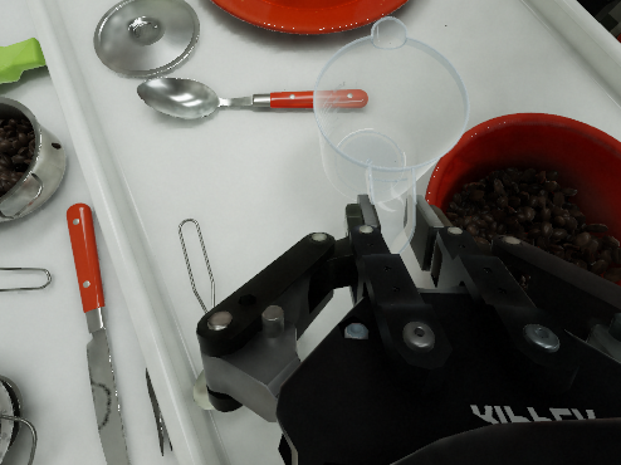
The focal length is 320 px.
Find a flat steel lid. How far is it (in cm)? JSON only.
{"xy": [169, 38], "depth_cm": 30.3}
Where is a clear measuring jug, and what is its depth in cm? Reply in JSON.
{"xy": [385, 133], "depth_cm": 25.7}
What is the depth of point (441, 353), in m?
0.065
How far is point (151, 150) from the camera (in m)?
0.275
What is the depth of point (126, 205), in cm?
25.3
